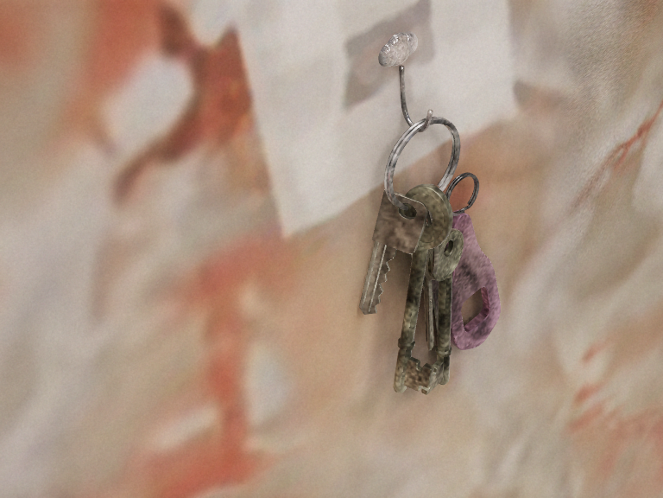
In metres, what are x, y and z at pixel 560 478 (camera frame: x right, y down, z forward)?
(0.112, 0.112, 0.587)

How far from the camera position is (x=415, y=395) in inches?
18.39

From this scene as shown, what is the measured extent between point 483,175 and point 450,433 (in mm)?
122

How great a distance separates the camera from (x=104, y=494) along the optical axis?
1.225 feet

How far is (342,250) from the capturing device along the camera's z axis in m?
0.398

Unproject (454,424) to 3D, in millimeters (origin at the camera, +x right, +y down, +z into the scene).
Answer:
(51, 72, 497)

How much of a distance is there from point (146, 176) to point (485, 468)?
26.2cm

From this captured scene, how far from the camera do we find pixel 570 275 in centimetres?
50.7

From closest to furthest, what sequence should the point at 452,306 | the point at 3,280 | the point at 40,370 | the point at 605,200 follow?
1. the point at 3,280
2. the point at 40,370
3. the point at 452,306
4. the point at 605,200

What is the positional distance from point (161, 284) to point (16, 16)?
0.319ft

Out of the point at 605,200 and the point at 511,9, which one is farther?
the point at 605,200

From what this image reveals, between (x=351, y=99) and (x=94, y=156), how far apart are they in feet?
0.295

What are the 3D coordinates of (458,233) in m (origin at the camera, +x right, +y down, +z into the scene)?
(0.044, -0.006, 0.416)

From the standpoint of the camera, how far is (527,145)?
0.443m

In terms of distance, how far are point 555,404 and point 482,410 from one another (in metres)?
0.057

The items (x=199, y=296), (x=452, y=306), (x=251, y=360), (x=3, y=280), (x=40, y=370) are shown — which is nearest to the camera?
(x=3, y=280)

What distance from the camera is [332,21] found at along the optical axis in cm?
34.9

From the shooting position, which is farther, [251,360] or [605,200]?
[605,200]

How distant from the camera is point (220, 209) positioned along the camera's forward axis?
0.352 metres

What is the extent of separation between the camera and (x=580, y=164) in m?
0.474

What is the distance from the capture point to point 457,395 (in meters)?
0.489

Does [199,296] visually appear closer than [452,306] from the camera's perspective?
Yes

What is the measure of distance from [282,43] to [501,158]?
124 millimetres
